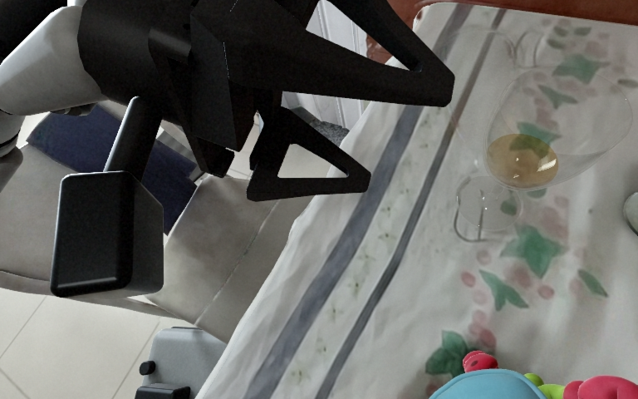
Along the camera's viewing axis, pixel (189,92) is 11.1 cm out.
From the camera's viewpoint, the closer of pixel (173,112) and the clear stemmed glass @ (537,110) is pixel (173,112).
Measured from the camera, pixel (190,94) is 11.1 cm away.
The image puts pixel (289,47) at a depth of 8.2 cm.
